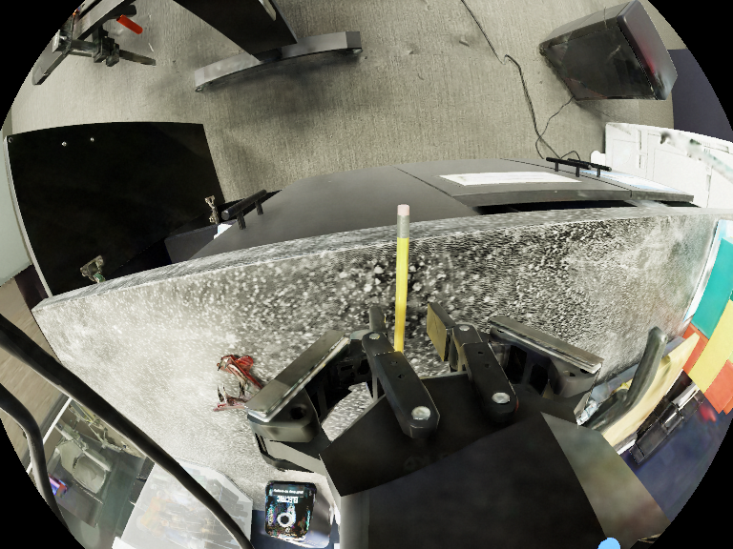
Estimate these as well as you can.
[request] What's the range from the camera to the open cabinet door @ (110, 181)?
[reply] 0.354 m
[request] the depth at pixel (152, 157)?
[reply] 0.488 m
[request] How far is the black bin @ (572, 57) from me, looking through this camera?
[reply] 0.577 m
[request] Tell me how far into the scene the black electric pencil sharpener @ (303, 505) sits, measured from the camera.
[reply] 0.295 m
[request] What is the distance between the camera and pixel (62, 288)?
[reply] 0.233 m
[request] Tell me the distance from the camera to pixel (374, 273).
[reply] 0.178 m
[request] distance from camera to pixel (303, 117)?
[reply] 0.849 m
